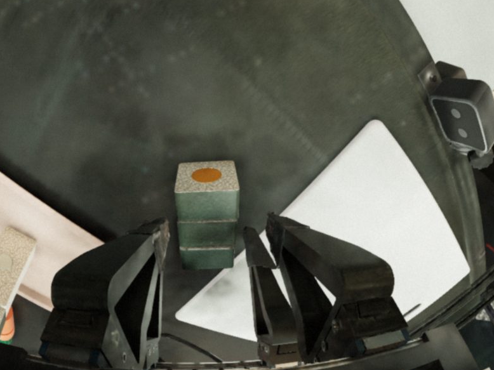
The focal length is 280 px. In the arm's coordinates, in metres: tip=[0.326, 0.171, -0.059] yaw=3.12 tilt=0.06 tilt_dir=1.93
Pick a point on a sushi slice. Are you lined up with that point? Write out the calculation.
Sushi slice: at (205, 228)
Where the gripper would land: (215, 205)
Error right in the image ~ -0.007 m
Error up in the image ~ -0.017 m
Image right, in the arm's axes = (cos(yaw), sin(yaw)) = (cos(3.12), sin(3.12)) = (-1.000, 0.022)
Image up, in the arm's axes = (-sin(yaw), cos(yaw)) = (-0.022, -1.000)
Move = error right * image right + error up * image up = -0.007 * (-1.000, 0.022) + (-0.017) * (-0.022, -1.000) = (0.007, 0.017) m
Goal = tip + move = (0.326, 0.171) + (0.007, 0.017) = (0.333, 0.188) m
Length of the move = sqrt(0.007**2 + 0.017**2) = 0.018 m
Lined up (within 0.02 m)? 0.018 < 0.02, so yes
